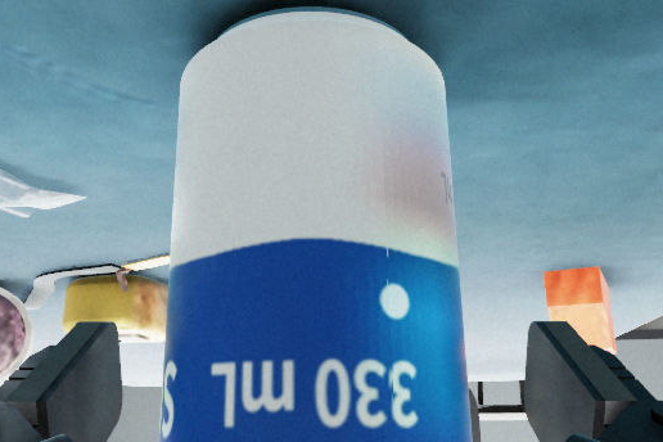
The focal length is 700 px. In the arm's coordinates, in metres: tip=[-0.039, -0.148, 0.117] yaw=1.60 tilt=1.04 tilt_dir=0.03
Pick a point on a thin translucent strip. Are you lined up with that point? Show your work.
Thin translucent strip: pixel (0, 192)
Where the gripper would land if lowered vertically: (323, 90)
Offset right in the picture ≈ -0.108 m
Offset up in the picture ≈ -0.065 m
Picture right, in the arm's axes = (cos(yaw), sin(yaw)) = (cos(1.60), sin(1.60)) = (-0.029, 1.000)
Picture up, in the arm's axes = (-sin(yaw), cos(yaw)) = (-1.000, -0.029)
Move = offset right * picture right + offset up * picture up = -0.108 * (-0.029, 1.000) + (-0.065) * (-1.000, -0.029) = (0.068, -0.106) m
Target = tip + move = (-0.039, -0.148) + (0.068, -0.106) = (0.029, -0.254) m
Length of the move = sqrt(0.068^2 + (-0.106)^2) = 0.126 m
Lined up (within 0.02 m)? 0.126 >= 0.02, so no
